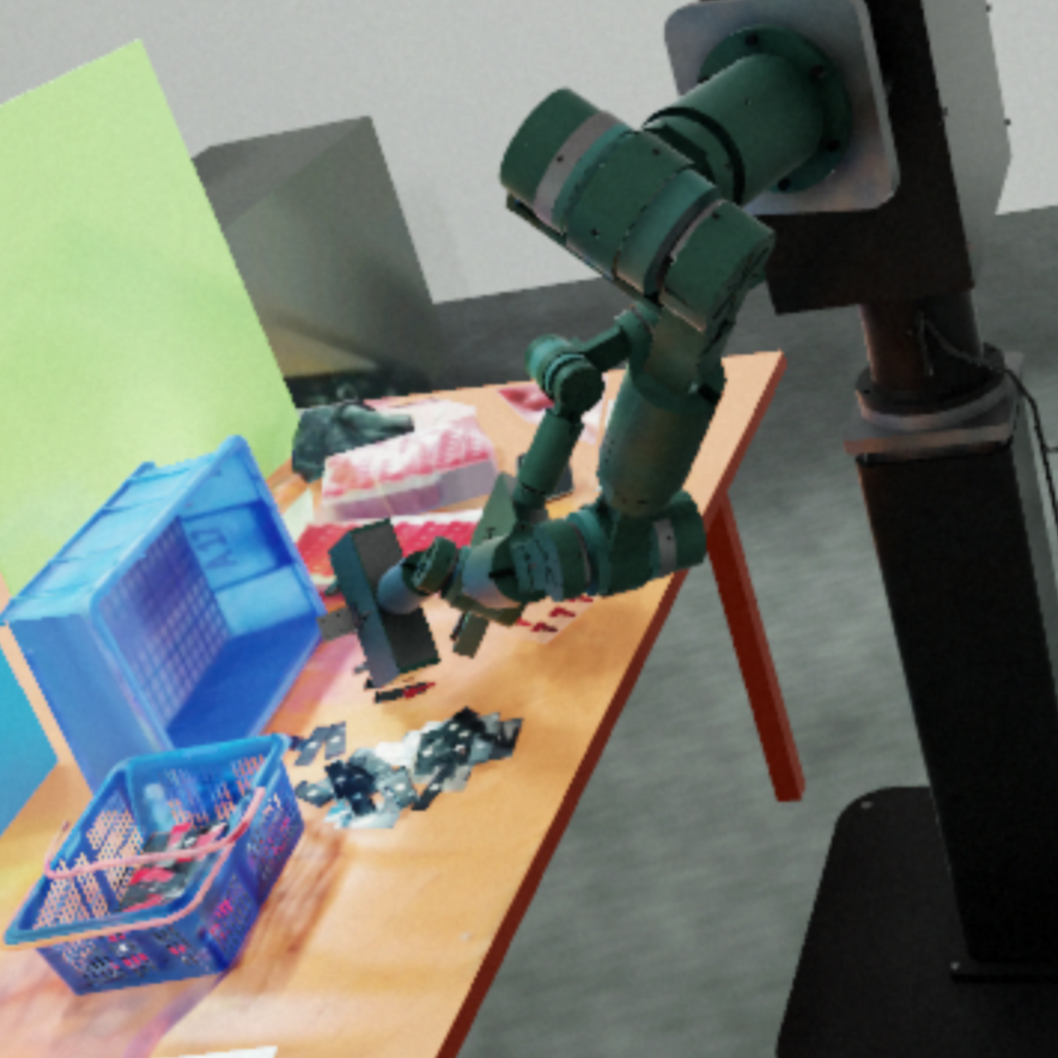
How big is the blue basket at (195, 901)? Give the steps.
True size ~ 25.4 cm
Opposite edges: (89, 995), (232, 739)
Size in the image = sqrt((232 - 89)**2 + (995 - 739)**2) = 293 px
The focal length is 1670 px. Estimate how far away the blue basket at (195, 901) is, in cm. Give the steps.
Depth = focal length * true size / size in the image = 1670 * 25.4 / 293 = 144.8 cm
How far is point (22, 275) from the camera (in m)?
1.984
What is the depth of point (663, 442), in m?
1.105
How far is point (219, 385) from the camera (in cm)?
231.4
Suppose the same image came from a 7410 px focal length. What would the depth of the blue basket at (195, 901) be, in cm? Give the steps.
Depth = focal length * true size / size in the image = 7410 * 25.4 / 293 = 642.4 cm
